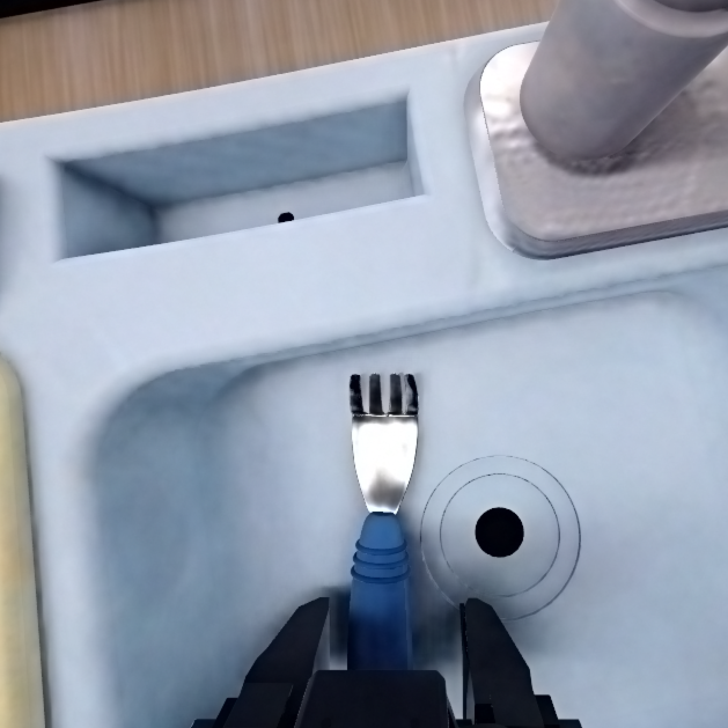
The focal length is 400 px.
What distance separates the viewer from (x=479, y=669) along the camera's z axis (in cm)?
12.5

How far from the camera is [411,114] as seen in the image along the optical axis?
0.310ft

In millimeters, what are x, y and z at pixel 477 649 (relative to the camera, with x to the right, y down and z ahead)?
(36, 80, 132)

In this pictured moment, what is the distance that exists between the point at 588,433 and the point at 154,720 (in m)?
0.155

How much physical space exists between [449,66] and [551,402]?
0.123 m

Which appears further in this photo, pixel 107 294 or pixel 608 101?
pixel 107 294

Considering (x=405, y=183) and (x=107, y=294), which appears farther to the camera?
(x=405, y=183)

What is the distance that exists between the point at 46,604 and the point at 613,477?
0.568 ft

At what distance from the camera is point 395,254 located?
98 millimetres

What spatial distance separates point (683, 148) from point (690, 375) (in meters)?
0.102

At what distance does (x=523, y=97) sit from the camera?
3.08 inches

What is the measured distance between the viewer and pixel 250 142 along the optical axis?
0.357 ft

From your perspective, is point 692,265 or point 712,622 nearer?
point 692,265

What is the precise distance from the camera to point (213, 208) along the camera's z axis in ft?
0.470

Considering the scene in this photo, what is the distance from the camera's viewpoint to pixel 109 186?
0.418 feet

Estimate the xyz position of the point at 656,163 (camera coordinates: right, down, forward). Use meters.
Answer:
(0.070, -0.048, 0.078)

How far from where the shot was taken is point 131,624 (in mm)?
128
